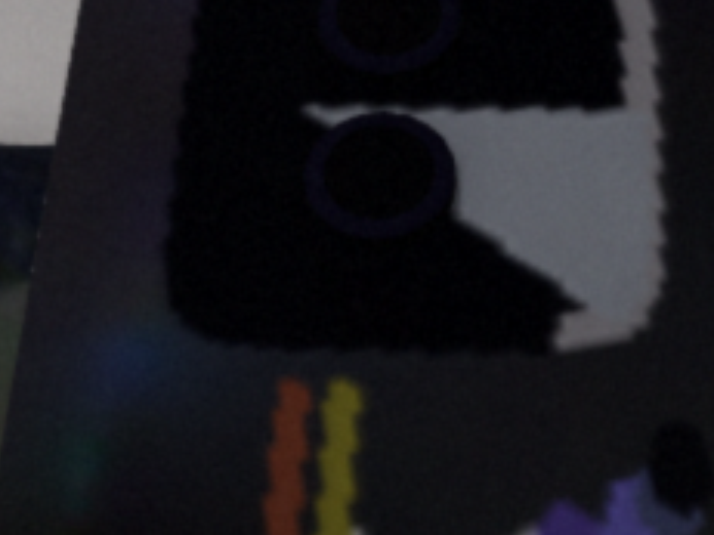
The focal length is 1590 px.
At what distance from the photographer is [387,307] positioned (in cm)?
13.1

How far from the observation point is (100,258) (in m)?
0.14

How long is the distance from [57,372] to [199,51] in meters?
0.03

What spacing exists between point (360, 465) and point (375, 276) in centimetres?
1.7

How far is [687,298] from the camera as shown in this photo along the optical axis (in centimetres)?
12.9

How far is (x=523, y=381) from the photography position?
12.6 cm

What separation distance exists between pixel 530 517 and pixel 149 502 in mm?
29

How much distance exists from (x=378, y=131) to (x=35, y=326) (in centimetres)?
3.3

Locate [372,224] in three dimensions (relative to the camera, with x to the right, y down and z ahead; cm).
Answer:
(0.1, -0.4, 13.3)

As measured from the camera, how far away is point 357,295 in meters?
0.13

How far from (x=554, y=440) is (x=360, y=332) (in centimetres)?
1.8

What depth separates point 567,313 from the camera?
0.424 feet

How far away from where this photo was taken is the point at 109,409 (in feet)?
0.42

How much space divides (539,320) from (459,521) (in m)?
0.02

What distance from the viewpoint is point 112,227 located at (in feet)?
0.45

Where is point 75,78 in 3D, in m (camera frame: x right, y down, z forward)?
(-0.025, -0.017, 0.145)

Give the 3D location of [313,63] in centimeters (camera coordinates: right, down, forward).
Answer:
(-0.4, -1.8, 14.4)

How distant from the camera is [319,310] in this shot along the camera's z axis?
13.1cm
